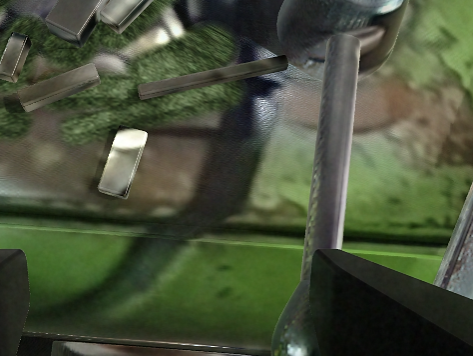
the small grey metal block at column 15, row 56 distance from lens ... 0.273 m
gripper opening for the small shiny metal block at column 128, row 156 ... 0.014 m
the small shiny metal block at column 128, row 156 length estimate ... 0.033 m
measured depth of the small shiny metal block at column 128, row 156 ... 0.263 m
